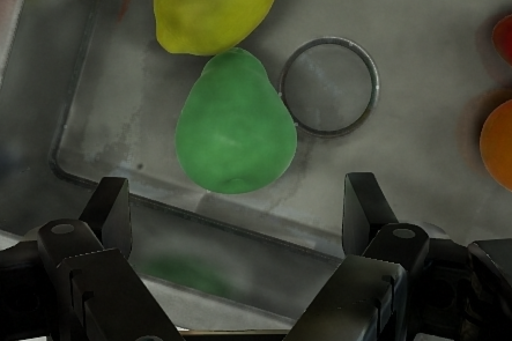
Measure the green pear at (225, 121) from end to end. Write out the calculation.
Actual size ≈ 5.0 cm
Edges: (200, 76), (262, 188)
Size in the image = √((262 - 200)² + (188 - 76)²) = 128 px
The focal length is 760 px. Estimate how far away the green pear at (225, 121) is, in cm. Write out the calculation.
Distance = focal length · actual size / size in the image = 760 · 5.0 / 128 = 29.7 cm
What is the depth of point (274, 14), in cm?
31.4
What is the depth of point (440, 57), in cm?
31.6
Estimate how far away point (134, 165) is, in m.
0.323
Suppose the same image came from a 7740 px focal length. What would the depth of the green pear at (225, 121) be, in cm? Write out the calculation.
Distance = focal length · actual size / size in the image = 7740 · 5.0 / 128 = 302.3 cm
